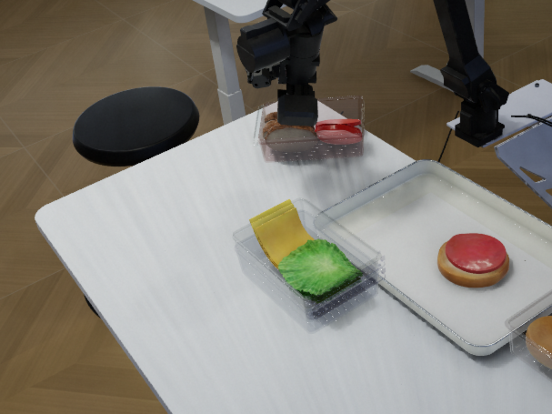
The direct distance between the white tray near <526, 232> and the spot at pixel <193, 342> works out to 0.53 metres.
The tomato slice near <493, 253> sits 1.22 metres from the camera.
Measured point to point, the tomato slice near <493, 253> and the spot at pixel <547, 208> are 1.50 metres apart.
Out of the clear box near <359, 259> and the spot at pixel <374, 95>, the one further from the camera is the spot at pixel <374, 95>.
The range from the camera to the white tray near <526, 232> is 1.29 metres.
